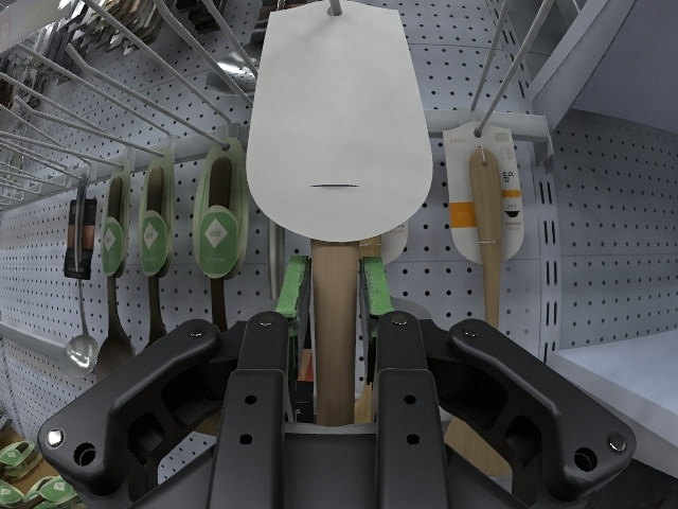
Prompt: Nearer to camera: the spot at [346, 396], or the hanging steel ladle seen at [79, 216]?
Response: the spot at [346, 396]

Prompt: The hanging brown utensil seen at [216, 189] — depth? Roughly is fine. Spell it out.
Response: thirty-two centimetres

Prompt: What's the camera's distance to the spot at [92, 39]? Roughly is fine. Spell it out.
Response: thirty-seven centimetres

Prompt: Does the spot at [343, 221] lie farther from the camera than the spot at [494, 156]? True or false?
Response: false

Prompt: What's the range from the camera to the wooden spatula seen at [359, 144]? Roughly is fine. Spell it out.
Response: twelve centimetres

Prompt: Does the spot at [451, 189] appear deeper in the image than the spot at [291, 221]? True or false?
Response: true

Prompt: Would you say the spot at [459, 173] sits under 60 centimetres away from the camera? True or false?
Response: true

